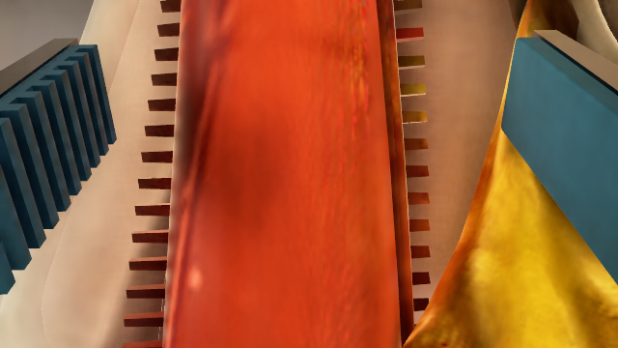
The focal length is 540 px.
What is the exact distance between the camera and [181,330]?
86 mm

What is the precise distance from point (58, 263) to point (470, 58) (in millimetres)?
101

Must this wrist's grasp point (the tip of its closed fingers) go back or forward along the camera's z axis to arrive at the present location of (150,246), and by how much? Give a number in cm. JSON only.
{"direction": "forward", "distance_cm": 2.8}

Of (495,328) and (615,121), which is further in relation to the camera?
(495,328)

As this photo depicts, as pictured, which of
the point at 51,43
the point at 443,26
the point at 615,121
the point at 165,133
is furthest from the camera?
the point at 443,26

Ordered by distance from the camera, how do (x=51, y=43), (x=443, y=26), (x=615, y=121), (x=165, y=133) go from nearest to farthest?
(x=615, y=121)
(x=51, y=43)
(x=165, y=133)
(x=443, y=26)

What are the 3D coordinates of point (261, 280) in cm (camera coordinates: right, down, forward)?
(-0.7, 1.6, 8.0)

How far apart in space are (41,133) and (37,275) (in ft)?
0.197

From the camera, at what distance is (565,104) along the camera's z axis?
68 mm

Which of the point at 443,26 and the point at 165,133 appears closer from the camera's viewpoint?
the point at 165,133

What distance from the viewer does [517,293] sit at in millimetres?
87

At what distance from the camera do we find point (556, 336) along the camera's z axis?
8.8 cm

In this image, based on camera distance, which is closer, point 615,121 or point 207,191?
point 615,121

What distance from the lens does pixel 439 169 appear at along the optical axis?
0.121 m

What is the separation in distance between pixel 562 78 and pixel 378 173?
31 mm

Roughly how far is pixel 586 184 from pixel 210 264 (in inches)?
2.08

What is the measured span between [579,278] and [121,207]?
0.089 metres

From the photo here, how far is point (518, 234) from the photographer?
8.8 centimetres

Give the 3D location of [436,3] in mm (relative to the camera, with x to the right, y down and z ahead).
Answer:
(29, -39, 124)

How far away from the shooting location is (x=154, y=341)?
0.097m

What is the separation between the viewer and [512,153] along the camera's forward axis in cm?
8.9

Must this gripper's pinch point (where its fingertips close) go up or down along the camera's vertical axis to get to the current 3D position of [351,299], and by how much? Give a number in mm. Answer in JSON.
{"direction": "down", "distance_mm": 33}

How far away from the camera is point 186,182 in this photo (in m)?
0.088

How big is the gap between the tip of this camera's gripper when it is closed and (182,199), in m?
0.027

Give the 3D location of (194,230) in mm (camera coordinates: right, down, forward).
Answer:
(-18, 9, 86)

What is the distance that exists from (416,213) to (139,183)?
0.193ft

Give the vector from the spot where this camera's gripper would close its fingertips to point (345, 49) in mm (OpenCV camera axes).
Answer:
(6, -6, -2)
